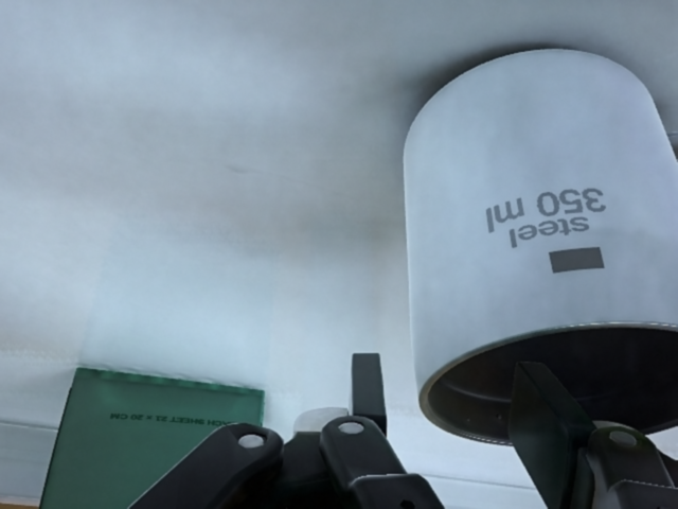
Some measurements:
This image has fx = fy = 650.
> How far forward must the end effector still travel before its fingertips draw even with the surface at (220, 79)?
0.060 meters in the pointing direction.
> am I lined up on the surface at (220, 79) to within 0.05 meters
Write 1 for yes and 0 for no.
0
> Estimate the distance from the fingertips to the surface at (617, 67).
Around 0.107 meters to the surface at (617, 67).
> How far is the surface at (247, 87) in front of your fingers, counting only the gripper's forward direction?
It's 0.062 meters.
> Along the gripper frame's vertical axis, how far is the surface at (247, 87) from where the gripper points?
The gripper should go 0.075 meters up.
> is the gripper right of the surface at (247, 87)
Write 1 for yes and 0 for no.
1
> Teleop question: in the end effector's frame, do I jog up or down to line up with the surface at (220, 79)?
It's up.
